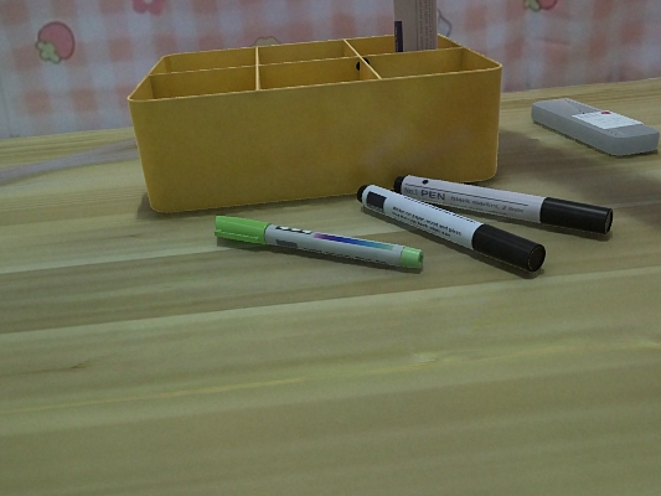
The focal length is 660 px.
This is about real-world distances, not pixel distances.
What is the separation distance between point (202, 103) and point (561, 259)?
0.247m

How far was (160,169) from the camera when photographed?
0.458 m

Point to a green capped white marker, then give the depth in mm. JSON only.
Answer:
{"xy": [376, 252], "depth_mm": 372}

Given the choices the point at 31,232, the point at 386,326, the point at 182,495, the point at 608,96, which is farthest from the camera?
the point at 608,96

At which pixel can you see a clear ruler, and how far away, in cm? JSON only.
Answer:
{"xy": [110, 156], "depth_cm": 61.2}

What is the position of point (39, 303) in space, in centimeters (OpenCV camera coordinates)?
(-16.0, 3.0, 36.5)

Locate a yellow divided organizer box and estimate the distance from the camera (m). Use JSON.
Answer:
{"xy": [402, 99], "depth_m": 0.454}

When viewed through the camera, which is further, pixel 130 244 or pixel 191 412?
pixel 130 244

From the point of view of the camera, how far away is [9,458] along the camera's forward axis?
25.2cm

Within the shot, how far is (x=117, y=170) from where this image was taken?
580 mm

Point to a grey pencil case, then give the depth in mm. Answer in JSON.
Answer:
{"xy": [583, 127], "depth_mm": 548}

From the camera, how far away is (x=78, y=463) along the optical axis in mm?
247

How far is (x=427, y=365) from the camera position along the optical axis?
28.7 centimetres

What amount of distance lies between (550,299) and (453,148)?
6.87 inches

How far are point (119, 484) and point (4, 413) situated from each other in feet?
0.248

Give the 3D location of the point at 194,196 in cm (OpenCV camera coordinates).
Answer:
(-9.6, -3.6, 46.9)

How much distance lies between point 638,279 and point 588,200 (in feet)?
0.371

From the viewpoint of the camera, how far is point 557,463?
22.9cm

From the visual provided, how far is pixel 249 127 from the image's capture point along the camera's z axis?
452 mm

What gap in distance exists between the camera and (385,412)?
0.260m

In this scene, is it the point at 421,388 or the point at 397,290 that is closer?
the point at 421,388
